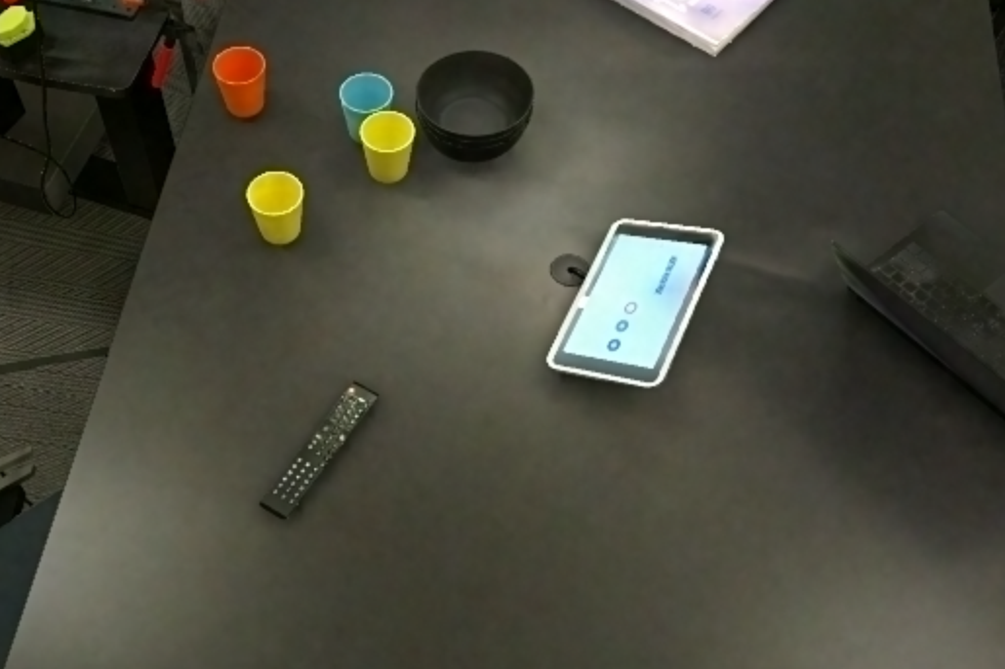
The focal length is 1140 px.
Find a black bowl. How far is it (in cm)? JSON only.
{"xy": [455, 110], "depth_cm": 170.9}
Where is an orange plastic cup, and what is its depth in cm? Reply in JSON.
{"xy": [242, 92], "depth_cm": 168.6}
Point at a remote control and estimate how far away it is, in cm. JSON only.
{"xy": [307, 474], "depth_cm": 142.1}
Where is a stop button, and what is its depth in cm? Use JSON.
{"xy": [18, 32], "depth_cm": 175.4}
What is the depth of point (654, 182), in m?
1.671
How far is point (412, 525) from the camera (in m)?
1.403
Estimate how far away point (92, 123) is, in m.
2.489
